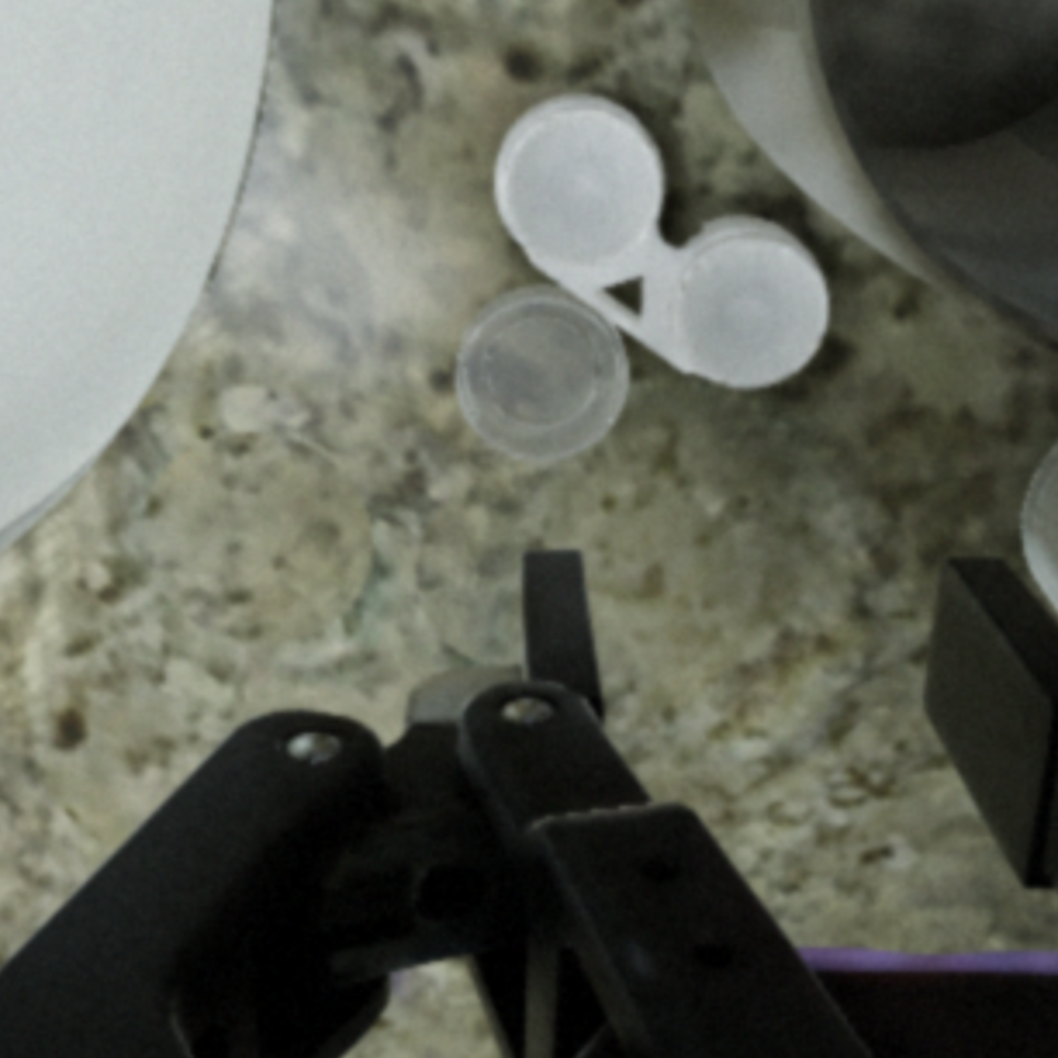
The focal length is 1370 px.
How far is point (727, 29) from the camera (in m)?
0.147
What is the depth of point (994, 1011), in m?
0.090
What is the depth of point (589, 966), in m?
0.090
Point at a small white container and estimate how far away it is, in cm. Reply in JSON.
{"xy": [707, 326], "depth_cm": 22.8}
